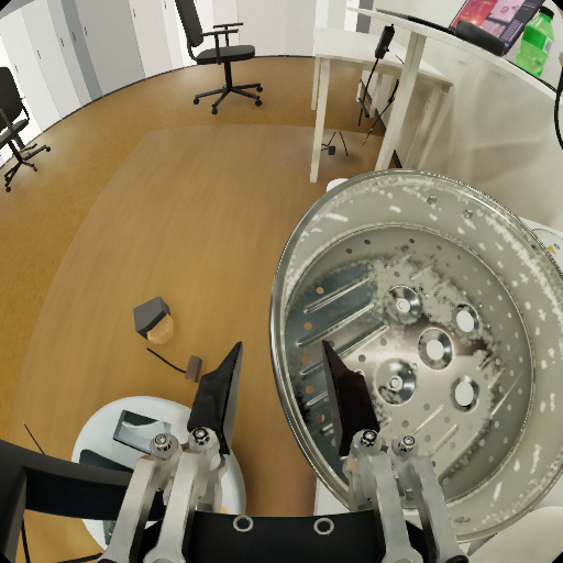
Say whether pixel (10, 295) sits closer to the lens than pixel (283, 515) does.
No
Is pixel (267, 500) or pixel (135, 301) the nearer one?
pixel (267, 500)
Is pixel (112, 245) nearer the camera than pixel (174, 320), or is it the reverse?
pixel (174, 320)
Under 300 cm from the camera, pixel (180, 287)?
Yes
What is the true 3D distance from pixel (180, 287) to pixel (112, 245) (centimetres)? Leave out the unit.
50.9
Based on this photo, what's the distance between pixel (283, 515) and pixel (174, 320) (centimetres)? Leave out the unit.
83.0
